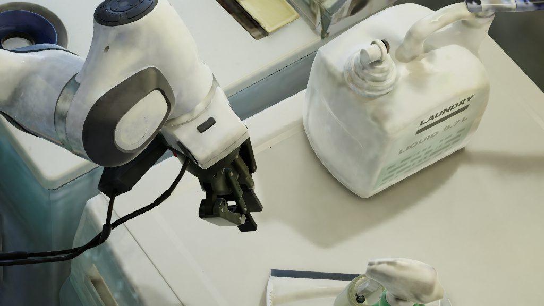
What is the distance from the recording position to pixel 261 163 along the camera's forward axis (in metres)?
1.780

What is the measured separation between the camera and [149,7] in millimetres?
1307

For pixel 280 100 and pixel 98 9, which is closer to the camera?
pixel 98 9

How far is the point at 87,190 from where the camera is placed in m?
1.890

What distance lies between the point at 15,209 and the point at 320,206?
534 mm

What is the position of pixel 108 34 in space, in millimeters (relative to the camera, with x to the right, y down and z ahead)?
(-163, -119, 1300)

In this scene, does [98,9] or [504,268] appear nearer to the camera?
[98,9]

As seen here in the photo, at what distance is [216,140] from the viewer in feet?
4.478

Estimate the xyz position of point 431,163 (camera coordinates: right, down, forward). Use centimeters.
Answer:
(22.1, 1.4, 181.0)

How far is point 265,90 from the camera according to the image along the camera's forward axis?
2.024 m

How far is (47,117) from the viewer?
132.6 centimetres

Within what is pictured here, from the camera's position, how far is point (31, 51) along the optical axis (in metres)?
1.371

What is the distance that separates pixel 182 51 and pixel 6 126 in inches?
23.09

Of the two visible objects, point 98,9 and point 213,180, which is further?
point 213,180

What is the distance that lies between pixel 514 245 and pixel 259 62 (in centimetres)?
48.3

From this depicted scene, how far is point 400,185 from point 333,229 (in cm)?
12.4

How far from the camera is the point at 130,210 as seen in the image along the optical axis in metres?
1.705

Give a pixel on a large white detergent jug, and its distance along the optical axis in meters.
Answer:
[421, 67], 1.640 meters
